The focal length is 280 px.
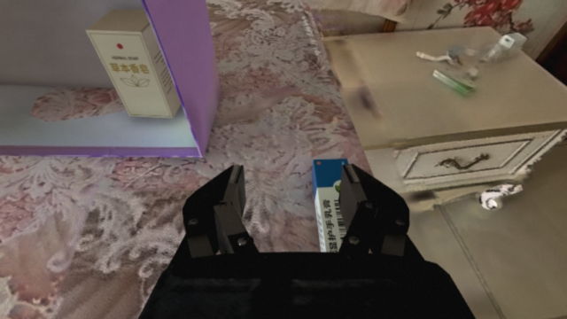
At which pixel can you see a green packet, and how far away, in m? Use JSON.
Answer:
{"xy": [448, 78], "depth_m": 0.758}

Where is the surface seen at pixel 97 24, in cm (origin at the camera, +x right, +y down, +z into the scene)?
(-16.9, -12.3, 25.2)

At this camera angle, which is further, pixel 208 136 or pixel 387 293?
pixel 208 136

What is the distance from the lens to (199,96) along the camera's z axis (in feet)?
0.898

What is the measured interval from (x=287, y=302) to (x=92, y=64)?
389 millimetres

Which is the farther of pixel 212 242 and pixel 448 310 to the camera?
pixel 212 242

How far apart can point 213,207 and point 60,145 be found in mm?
272

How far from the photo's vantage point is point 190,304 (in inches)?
2.71

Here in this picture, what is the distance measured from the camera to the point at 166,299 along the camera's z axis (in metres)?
0.070

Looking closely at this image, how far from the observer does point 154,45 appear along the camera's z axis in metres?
0.265

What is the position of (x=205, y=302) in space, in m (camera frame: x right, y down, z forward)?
(-0.020, 0.036, 0.069)

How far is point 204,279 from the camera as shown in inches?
2.96

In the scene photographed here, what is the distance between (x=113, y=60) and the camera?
0.265 metres

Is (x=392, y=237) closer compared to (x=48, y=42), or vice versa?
(x=392, y=237)

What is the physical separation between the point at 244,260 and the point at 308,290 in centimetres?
2.1

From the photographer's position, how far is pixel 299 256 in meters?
0.082

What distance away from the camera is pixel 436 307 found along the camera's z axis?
0.067 m

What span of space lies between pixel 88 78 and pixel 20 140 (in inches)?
4.09
